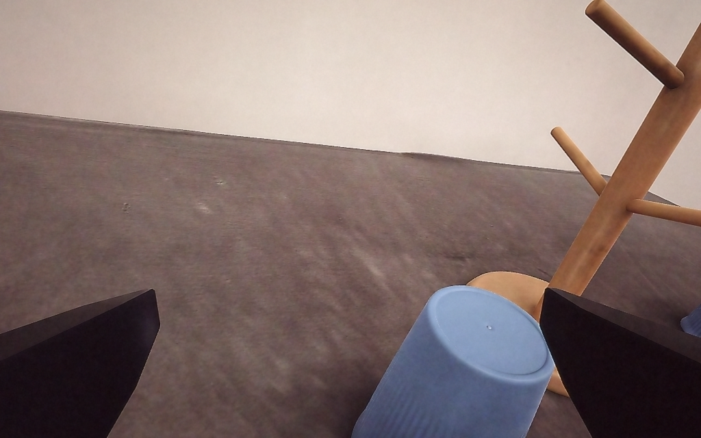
Question: What is the distance between pixel 84,412 and the wooden cup rack at 656,138, measured point to point in cm?
Answer: about 31.9 cm

Question: Distance from camera: which is greater, pixel 247,42 or the wooden cup rack at 656,138?
Answer: pixel 247,42

Question: If I'm looking through this camera, how far away is pixel 271,287 in cm?
Answer: about 31.1 cm

